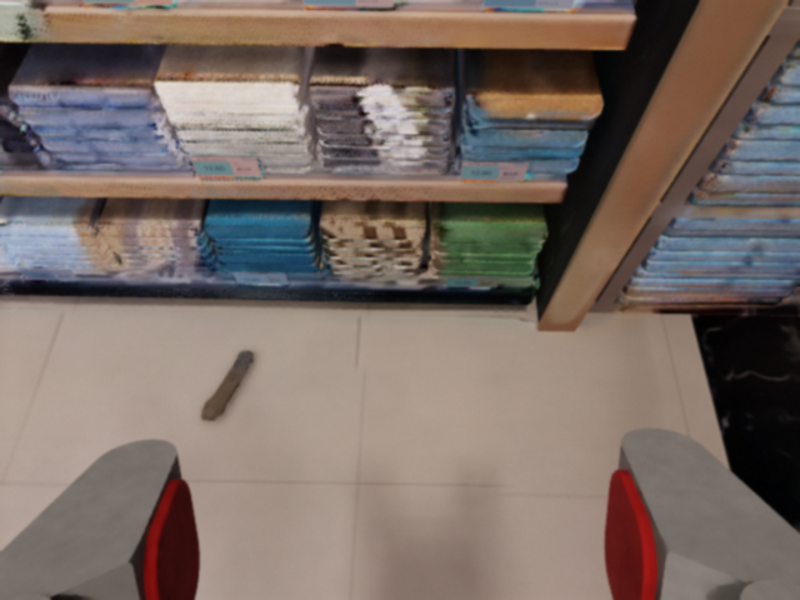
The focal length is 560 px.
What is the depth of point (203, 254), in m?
1.021
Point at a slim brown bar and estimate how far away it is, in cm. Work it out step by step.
Pixel: (218, 408)
Endpoints: (206, 419), (252, 352)
Span in pixels = √((252 - 206)² + (419 - 352)²) = 81 px
Actual span ≈ 14.8 cm
Distance from the camera = focal length × actual span / span in pixels = 560 × 14.8 / 81 = 102.3 cm
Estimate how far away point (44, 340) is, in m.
1.102
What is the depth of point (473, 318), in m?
1.134
